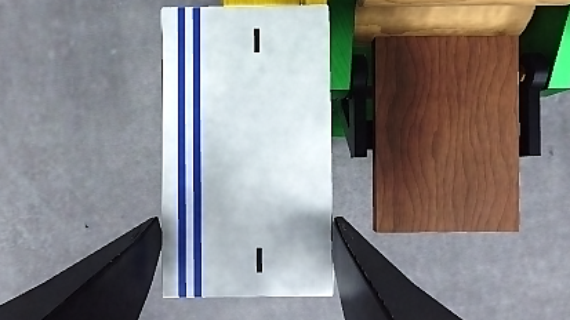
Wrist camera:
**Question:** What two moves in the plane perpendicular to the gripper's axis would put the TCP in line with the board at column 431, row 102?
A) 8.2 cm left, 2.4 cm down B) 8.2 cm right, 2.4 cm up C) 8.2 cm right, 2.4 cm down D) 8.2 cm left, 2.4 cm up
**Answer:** B)

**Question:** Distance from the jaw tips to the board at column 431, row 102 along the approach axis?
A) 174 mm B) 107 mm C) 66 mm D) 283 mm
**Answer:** C)

